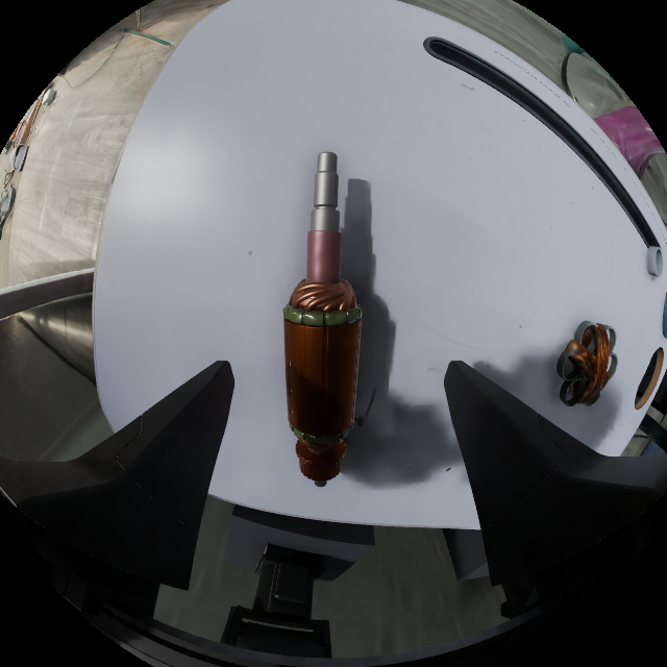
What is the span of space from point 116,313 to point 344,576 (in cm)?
50.4

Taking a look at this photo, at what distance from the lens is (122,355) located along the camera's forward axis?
13.4 centimetres

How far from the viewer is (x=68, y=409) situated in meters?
0.34

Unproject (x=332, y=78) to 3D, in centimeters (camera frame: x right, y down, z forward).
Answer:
(0.0, -12.8, 8.6)

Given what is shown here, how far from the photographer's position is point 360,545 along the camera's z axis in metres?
0.19

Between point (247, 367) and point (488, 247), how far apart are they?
0.460 feet

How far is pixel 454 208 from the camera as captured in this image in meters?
0.11

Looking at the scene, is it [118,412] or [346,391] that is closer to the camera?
[346,391]

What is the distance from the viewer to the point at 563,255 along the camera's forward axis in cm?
10.9

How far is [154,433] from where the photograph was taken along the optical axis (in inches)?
1.77

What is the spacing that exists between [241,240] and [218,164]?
0.04 m

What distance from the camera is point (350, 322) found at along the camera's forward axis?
3.81 inches

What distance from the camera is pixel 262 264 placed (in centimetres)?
11.7

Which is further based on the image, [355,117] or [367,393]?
[367,393]

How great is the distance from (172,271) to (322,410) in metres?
0.10

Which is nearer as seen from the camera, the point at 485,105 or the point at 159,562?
the point at 159,562

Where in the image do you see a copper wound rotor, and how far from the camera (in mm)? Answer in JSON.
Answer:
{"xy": [319, 401], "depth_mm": 101}

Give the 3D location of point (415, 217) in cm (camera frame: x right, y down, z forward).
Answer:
(3.8, -5.4, 10.9)
